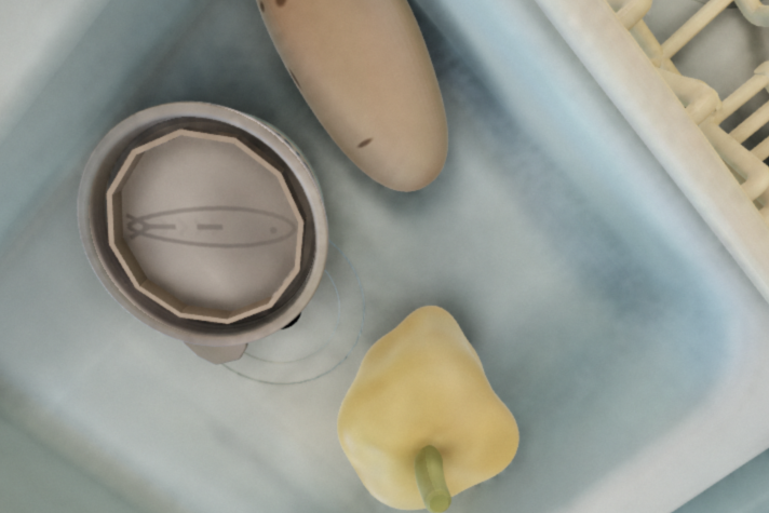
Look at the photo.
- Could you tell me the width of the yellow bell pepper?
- Around 1.7 in
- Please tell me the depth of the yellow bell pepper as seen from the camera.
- Around 6.2 in
